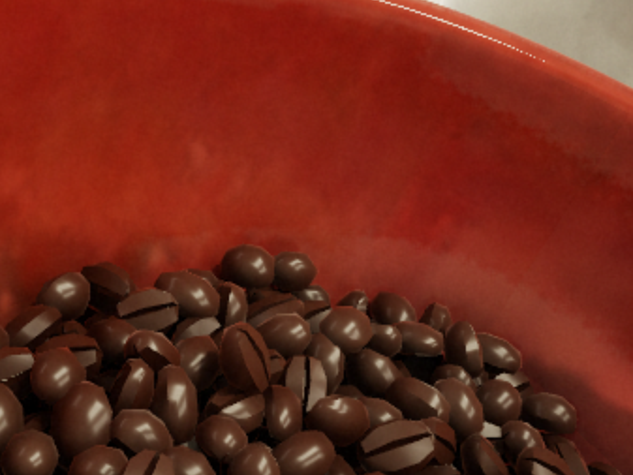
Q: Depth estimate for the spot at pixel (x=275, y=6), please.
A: Maybe 0.134 m.
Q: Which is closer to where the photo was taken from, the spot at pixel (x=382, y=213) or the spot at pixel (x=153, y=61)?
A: It looks like the spot at pixel (x=153, y=61) is nearer.
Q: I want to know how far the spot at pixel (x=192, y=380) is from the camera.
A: Maybe 0.121 m.
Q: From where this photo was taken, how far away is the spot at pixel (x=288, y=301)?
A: Roughly 0.140 m from the viewpoint.
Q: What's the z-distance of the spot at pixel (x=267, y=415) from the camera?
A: It's roughly 0.122 m from the lens.
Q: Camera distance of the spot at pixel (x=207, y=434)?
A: Roughly 0.114 m.
